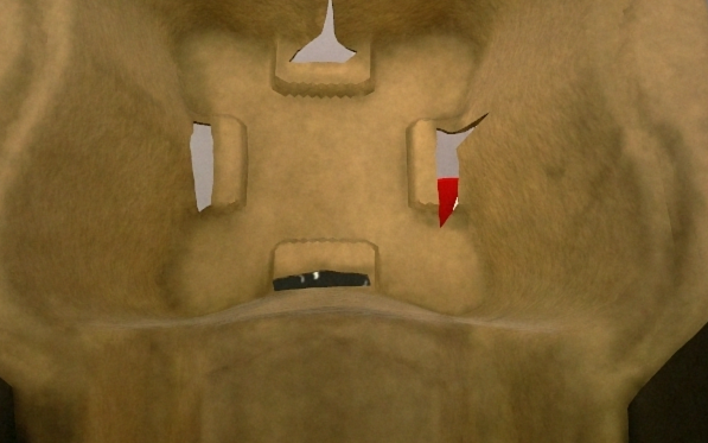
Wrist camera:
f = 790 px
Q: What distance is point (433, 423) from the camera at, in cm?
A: 9.3 centimetres
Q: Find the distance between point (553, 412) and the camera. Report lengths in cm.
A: 9.3 centimetres
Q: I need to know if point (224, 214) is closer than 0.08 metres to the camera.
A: no
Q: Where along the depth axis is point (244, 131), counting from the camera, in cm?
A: 14.6 centimetres
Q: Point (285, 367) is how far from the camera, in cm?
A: 9.2 centimetres
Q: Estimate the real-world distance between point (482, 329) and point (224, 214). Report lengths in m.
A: 0.055 metres
